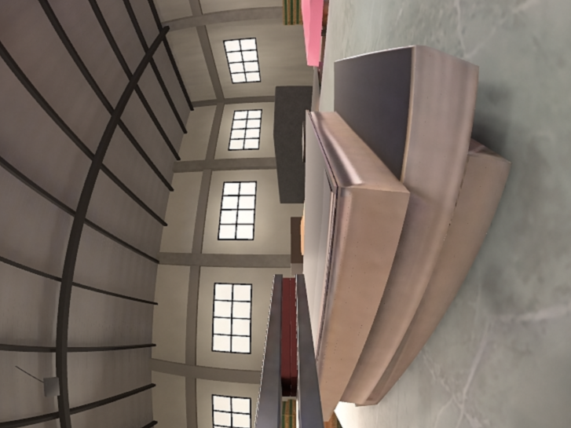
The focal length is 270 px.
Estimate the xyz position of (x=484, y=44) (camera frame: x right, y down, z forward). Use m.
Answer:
(0.133, -0.114, 0.117)

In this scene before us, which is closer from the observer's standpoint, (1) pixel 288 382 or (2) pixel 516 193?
(1) pixel 288 382

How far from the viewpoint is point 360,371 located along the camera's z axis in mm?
235

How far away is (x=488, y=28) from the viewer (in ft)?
0.353

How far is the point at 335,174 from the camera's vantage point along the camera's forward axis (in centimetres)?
13.8

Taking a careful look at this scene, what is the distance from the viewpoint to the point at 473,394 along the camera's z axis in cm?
12.5

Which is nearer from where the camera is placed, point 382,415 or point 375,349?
point 375,349

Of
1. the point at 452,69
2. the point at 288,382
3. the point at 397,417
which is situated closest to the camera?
the point at 288,382

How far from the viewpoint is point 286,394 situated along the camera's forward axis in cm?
7.8

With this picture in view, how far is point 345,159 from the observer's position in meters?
0.164

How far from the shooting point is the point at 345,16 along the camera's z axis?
1.605ft

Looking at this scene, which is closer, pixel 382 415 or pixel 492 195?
pixel 492 195

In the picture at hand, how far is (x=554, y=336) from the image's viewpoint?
0.072 meters

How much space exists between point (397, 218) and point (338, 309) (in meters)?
0.079

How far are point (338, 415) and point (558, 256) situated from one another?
2.481 feet

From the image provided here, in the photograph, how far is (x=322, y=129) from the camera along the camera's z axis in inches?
9.58

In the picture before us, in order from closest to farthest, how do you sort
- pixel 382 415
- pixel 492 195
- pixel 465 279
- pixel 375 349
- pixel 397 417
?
pixel 492 195
pixel 465 279
pixel 375 349
pixel 397 417
pixel 382 415

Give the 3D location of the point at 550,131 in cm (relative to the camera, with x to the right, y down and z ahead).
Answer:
(13.2, -4.2, 8.1)

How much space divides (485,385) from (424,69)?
0.644 ft

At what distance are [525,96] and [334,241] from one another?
14.2cm

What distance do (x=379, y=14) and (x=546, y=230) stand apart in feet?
1.187

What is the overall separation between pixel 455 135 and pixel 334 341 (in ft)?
0.557

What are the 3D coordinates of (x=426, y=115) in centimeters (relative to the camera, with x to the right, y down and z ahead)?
(7.0, -4.9, 11.2)
